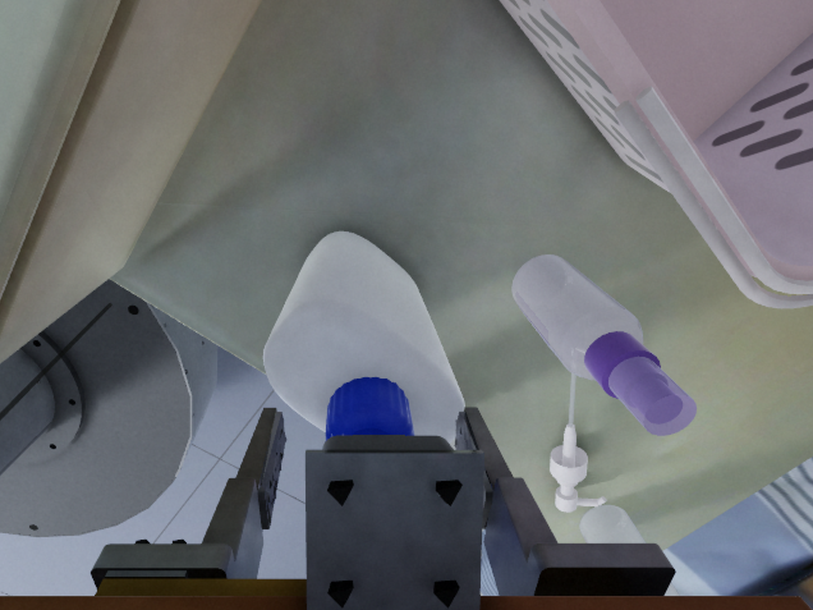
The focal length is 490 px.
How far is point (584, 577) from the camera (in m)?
0.100
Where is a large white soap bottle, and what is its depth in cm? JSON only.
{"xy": [320, 324], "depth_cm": 17.6}
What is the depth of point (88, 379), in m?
0.624
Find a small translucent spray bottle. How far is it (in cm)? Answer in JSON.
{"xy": [564, 329], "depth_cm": 22.9}
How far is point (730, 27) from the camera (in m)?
0.237
